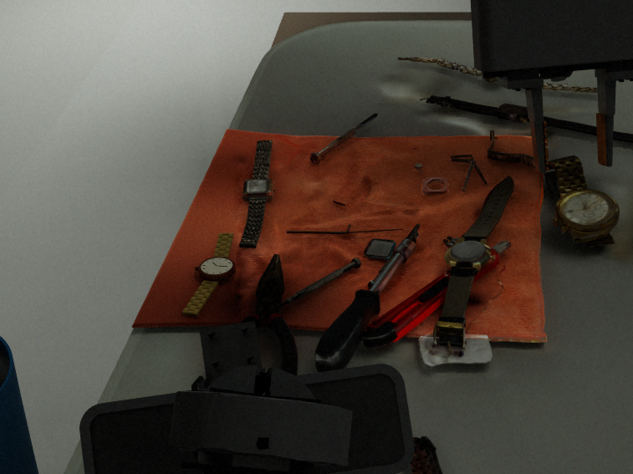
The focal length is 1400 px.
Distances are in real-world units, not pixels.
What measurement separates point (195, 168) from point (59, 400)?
75.2 centimetres

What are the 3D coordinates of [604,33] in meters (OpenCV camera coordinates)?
(0.209, -0.148, 1.020)

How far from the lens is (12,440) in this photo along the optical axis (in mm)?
1144

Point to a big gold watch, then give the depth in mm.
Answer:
[595, 224], 1008 mm

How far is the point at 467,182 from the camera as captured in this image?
110.9 cm

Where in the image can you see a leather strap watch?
(462, 251)

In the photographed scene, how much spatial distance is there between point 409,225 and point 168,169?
177.8 centimetres

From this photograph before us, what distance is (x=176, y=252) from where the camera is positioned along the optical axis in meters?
1.042

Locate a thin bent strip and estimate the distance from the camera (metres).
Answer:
(502, 156), 1.129 metres

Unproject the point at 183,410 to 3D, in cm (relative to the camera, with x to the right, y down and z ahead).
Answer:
(-4.1, 5.4, 43.3)

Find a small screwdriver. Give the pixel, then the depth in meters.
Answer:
[349,133], 1.179 meters

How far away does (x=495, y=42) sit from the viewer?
101.6 centimetres

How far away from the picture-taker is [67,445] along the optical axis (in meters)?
2.073

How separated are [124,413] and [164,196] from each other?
2.130 m

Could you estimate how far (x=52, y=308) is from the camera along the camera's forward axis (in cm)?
238.9

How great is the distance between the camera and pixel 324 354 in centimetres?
89.7

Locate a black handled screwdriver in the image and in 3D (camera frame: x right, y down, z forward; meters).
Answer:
[333, 347], at (0.011, 0.071, 0.899)

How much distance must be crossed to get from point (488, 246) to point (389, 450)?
17.92 inches

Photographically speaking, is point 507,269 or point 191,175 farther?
point 191,175

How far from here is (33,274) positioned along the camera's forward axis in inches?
97.79

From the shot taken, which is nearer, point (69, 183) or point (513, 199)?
point (513, 199)

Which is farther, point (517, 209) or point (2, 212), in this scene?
point (2, 212)

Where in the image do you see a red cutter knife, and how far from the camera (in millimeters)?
(415, 315), 934 millimeters
